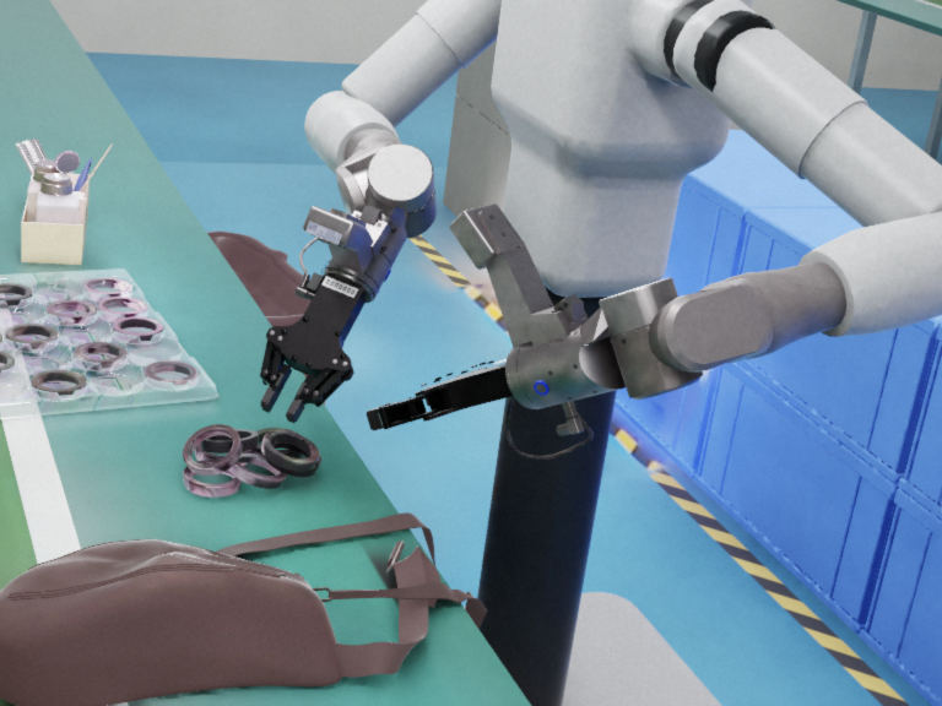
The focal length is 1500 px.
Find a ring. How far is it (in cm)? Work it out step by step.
Pixel: (312, 461)
Endpoints: (262, 441), (317, 460)
Size in pixels = √((317 - 262)² + (460 - 441)²) = 58 px
True size ≈ 5.5 cm
Depth = focal length × true size / size in pixels = 1500 × 5.5 / 58 = 142.2 cm
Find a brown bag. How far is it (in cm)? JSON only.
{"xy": [123, 640], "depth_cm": 109.9}
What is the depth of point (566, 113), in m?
1.540
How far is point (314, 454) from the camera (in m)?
1.451
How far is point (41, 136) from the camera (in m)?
2.455
